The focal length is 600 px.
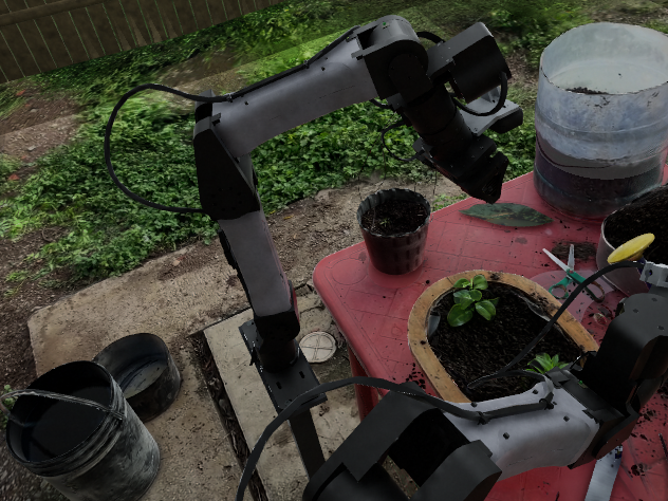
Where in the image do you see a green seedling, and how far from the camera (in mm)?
[466, 300], 900 mm

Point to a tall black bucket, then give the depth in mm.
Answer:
[45, 431], 1517 mm

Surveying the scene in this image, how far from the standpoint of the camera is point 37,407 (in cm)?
157.5

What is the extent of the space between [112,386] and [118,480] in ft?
0.837

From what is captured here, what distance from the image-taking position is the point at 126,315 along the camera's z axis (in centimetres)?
218.9

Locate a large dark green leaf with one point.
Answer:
(521, 215)

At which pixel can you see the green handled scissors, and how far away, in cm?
(570, 270), 106.6 cm

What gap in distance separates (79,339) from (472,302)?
5.427 ft

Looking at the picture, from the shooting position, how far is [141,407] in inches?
70.01

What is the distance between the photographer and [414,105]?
2.271 feet

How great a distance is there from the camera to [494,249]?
3.737 feet

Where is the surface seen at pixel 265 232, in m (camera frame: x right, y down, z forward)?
(-0.090, -0.024, 0.801)

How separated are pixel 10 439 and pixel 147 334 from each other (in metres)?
0.527

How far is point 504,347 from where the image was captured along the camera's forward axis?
878 millimetres

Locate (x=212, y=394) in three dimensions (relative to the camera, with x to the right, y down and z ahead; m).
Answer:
(-0.371, 0.443, 1.860)

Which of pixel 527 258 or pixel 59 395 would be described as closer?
pixel 527 258

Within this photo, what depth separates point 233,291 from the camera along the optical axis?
2.175 metres

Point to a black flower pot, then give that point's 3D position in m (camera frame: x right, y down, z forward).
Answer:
(390, 226), at (0.103, -0.043, 1.094)

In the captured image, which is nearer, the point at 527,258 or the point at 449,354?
the point at 449,354

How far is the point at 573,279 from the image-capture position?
1051mm

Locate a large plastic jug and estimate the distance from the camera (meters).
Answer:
[617, 88], 1.198 meters

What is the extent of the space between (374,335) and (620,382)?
0.521 meters

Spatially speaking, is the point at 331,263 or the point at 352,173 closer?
the point at 331,263
